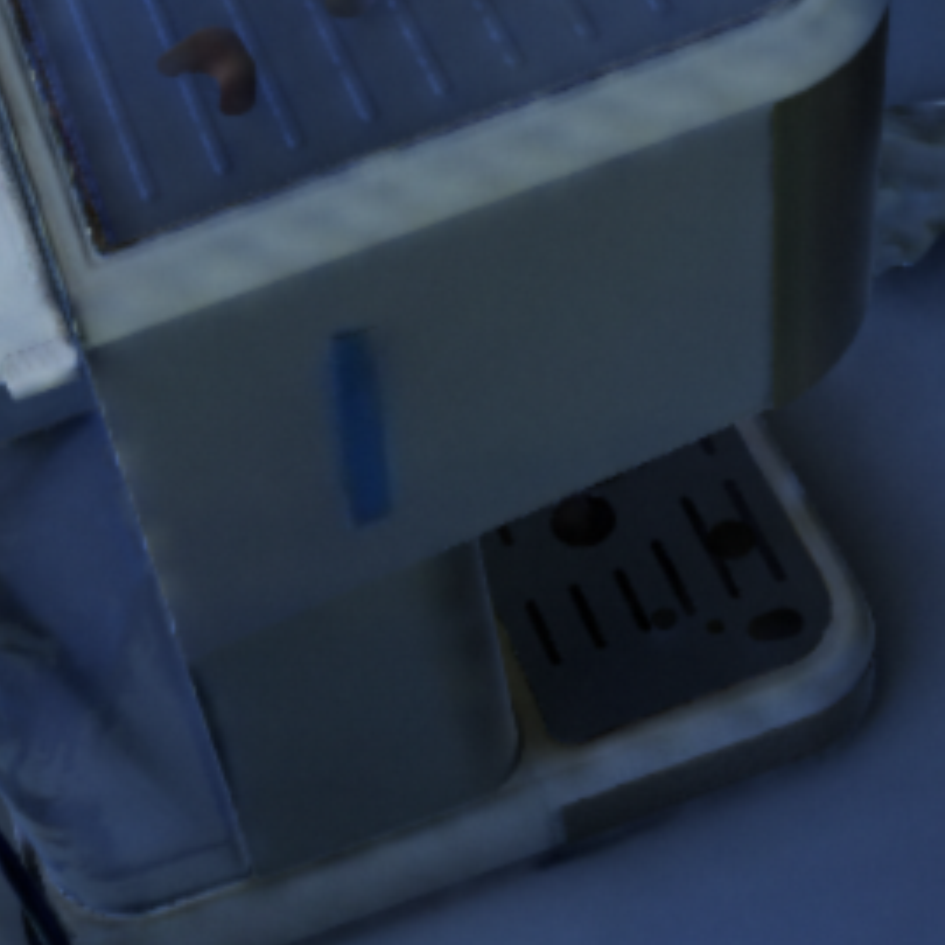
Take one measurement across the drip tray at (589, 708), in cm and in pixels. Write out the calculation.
Real size: about 9.0 cm
Edges: (514, 652), (794, 529)
Size in the image = sqrt((794 - 514)^2 + (652 - 529)^2) = 306 px
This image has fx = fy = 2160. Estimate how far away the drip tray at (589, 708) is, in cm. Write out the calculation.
Depth = focal length * real size / size in the image = 2160 * 9.0 / 306 = 63.5 cm
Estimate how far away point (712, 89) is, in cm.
41.6
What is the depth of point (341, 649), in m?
0.526
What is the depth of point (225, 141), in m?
0.437
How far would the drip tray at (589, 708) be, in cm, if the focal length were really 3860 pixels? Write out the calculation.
Depth = focal length * real size / size in the image = 3860 * 9.0 / 306 = 113.5 cm
